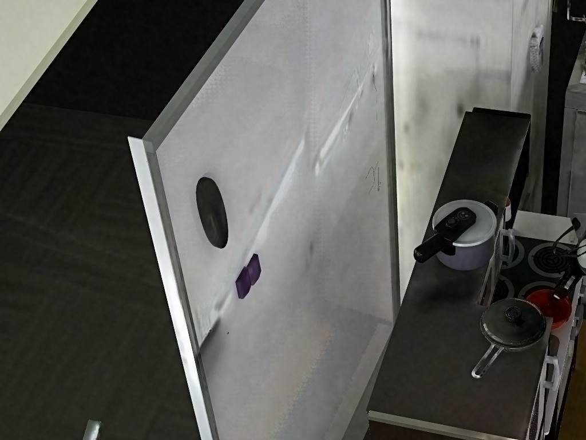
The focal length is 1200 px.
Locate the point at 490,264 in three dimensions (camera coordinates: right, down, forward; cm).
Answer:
(40.6, 9.1, 246.9)

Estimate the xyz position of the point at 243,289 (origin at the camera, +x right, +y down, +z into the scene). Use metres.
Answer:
(-0.096, 0.134, 2.320)

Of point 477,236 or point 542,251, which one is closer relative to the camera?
point 477,236

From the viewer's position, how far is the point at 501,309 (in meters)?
2.294

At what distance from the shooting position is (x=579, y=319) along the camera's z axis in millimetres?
2932

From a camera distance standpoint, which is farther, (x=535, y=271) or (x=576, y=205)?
(x=576, y=205)

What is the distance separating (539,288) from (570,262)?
20.3 cm

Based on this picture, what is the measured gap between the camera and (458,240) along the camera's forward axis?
2.373 meters

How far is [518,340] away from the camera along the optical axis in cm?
224.1

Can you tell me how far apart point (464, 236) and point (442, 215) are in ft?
0.245

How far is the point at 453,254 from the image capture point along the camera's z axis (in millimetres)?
2395

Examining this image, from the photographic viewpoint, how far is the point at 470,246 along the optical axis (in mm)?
2367

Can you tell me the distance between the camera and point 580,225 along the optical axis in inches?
104.10

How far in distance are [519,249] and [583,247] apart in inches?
18.88

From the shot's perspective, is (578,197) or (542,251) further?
(578,197)

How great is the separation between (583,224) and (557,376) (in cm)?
43.0

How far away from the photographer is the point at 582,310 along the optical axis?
295.3 centimetres
